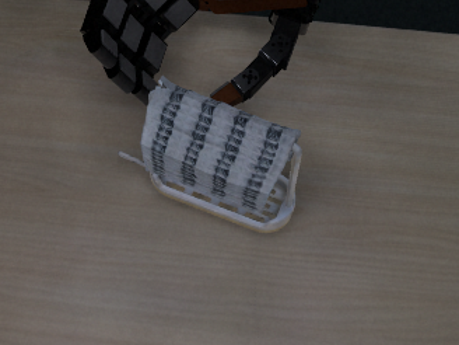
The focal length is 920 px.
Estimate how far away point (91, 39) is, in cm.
94.6
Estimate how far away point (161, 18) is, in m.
1.027
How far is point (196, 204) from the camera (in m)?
1.026
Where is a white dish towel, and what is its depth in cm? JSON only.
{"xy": [212, 132], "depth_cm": 87.1}
